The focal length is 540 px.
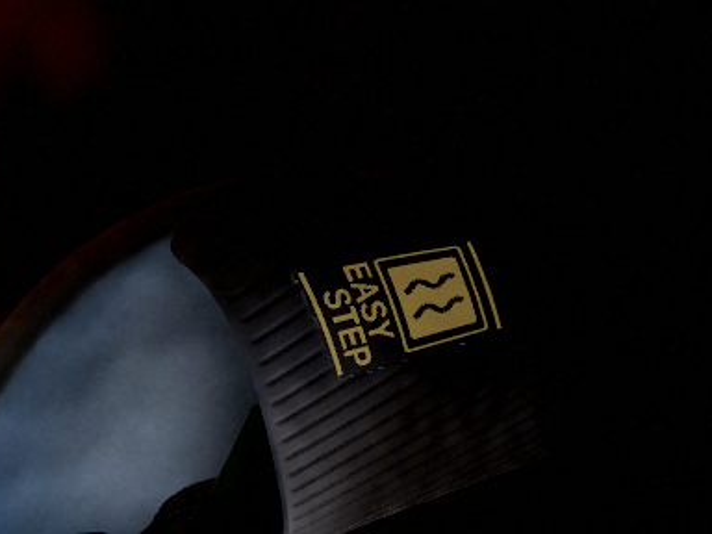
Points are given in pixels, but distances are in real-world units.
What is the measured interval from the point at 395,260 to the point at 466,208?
2.6 cm

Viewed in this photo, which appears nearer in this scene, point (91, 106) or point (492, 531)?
point (91, 106)

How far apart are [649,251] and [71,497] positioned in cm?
35.3

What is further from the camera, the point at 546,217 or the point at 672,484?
the point at 546,217

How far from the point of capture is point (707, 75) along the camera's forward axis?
33.3 centimetres

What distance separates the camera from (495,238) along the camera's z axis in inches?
5.51

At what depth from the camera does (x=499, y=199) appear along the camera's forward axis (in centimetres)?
14.5

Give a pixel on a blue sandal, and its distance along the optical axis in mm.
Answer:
(88,423), 140 mm

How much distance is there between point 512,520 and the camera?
0.623 feet

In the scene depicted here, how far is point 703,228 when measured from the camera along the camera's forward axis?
394mm

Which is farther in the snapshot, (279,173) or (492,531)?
(492,531)

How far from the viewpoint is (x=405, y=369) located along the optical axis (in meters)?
0.133

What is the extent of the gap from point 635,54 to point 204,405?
0.279 meters

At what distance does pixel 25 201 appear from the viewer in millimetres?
147

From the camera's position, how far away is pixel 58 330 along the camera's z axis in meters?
0.124

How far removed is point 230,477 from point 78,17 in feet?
0.395

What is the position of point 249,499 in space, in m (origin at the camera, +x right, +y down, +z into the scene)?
(-0.023, 0.051, 0.119)

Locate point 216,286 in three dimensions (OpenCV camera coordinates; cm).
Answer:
(-3.1, 0.4, 12.2)
